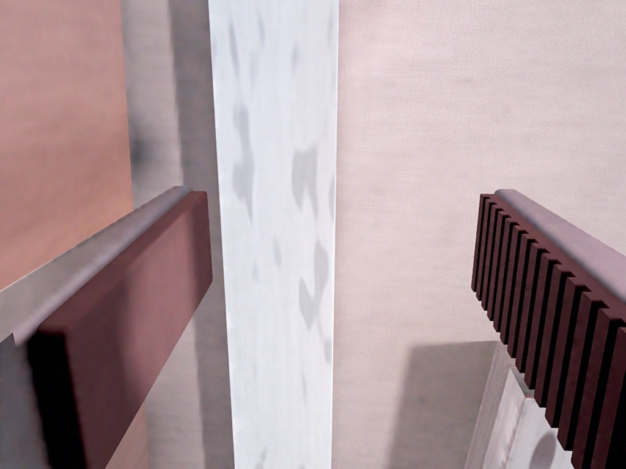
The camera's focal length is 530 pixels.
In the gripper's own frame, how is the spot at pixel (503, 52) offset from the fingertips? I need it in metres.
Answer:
right: 0.059 metres, then up: 0.036 metres, then forward: 0.107 metres
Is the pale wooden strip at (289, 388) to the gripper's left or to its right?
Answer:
left
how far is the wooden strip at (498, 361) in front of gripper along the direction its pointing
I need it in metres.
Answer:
0.099 metres
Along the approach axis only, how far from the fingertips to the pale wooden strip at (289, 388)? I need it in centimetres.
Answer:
8.8 centimetres
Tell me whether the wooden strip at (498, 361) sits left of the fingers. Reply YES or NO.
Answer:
NO
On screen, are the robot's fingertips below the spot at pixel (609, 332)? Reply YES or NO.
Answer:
NO
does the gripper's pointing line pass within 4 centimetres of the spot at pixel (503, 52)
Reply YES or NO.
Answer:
NO
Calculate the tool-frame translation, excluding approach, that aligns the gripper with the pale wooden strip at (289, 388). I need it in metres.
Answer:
left: 0.020 metres, then down: 0.097 metres
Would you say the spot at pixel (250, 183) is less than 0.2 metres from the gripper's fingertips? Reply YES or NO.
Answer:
YES
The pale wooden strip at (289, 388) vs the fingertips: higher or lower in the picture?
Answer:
lower
